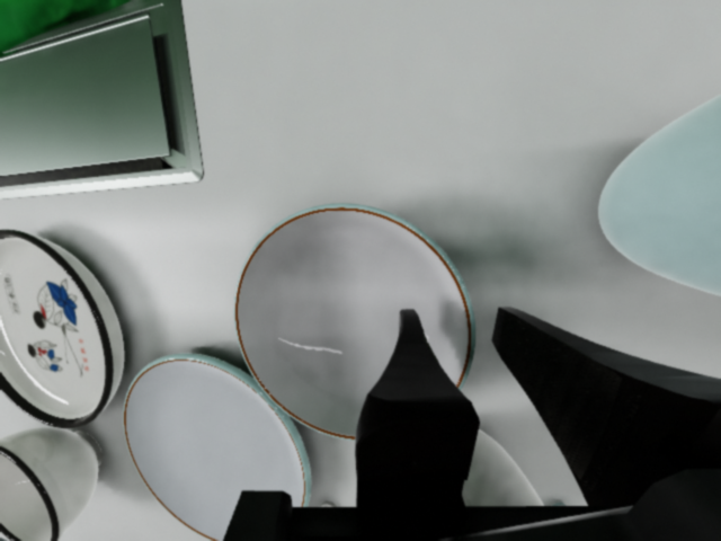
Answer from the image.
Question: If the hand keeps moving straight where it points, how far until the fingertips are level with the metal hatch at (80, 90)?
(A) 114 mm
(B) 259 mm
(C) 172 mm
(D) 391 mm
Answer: A

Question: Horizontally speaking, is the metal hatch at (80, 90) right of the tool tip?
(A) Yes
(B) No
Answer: B

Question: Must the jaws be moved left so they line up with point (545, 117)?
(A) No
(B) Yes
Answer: A

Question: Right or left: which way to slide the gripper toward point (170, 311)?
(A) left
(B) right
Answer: A

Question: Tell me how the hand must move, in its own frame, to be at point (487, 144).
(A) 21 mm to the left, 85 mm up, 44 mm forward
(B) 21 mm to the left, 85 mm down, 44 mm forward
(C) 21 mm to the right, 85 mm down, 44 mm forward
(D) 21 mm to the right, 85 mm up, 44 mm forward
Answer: D

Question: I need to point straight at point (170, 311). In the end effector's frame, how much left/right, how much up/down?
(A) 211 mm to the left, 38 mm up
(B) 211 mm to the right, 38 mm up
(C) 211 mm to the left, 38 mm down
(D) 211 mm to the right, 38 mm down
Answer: C

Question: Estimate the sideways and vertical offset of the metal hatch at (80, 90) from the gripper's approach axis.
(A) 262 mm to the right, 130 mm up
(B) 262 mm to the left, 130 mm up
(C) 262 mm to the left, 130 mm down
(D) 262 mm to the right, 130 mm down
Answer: B

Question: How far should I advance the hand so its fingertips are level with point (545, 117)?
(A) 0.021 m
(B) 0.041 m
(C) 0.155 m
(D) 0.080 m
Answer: B

